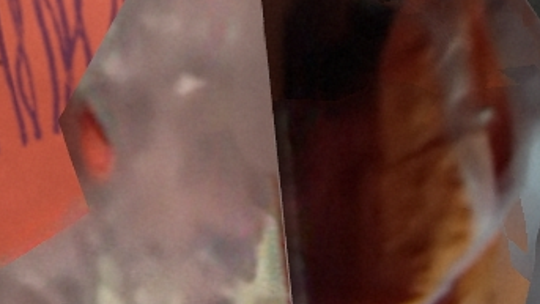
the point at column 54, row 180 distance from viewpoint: 201 mm
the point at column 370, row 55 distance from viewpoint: 542 mm
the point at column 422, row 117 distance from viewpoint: 544 mm
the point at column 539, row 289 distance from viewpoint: 648 mm
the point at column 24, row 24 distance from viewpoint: 183 mm
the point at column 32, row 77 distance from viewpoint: 188 mm
